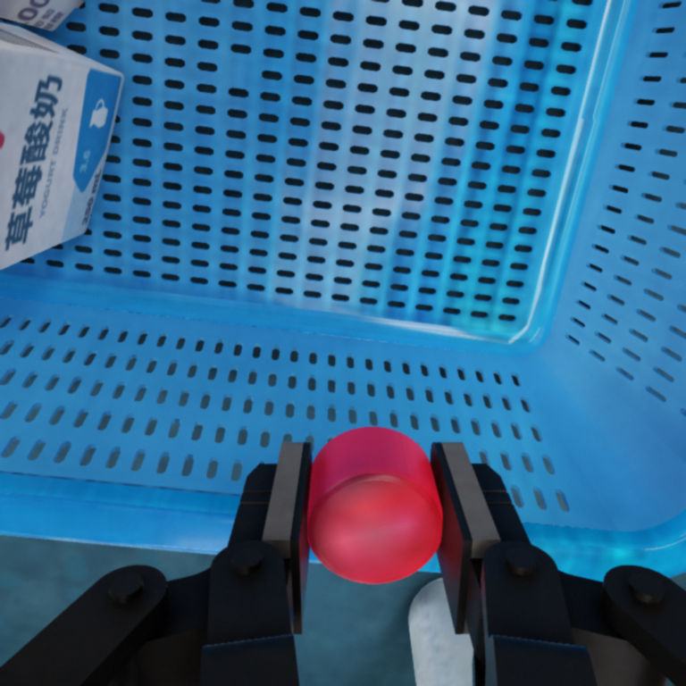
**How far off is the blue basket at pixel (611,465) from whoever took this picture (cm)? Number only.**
20.8

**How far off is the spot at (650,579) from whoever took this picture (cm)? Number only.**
9.6

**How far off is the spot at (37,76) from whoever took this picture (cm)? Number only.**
16.7

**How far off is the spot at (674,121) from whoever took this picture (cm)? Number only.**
19.9

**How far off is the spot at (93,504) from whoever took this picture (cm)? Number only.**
17.4

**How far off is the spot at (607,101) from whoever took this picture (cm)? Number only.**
22.6

